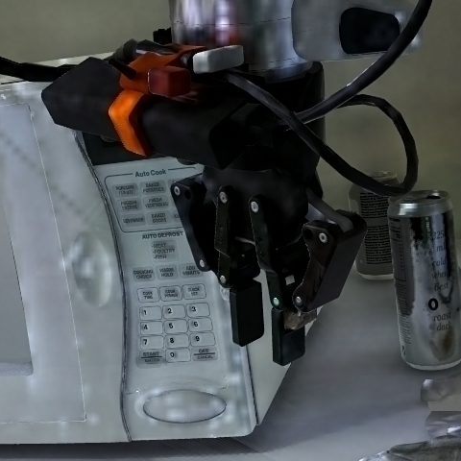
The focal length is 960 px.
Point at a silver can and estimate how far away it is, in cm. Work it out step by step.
Pixel: (429, 277)
Edges: (418, 190), (435, 369)
Size in the image = sqrt((435 - 418)^2 + (369 - 190)^2) = 180 px
Physical size ≈ 16.1 cm
Depth = focal length * physical size / size in the image = 960 * 16.1 / 180 = 85.9 cm
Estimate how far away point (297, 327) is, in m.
0.548
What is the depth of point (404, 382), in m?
0.842
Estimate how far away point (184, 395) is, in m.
0.740
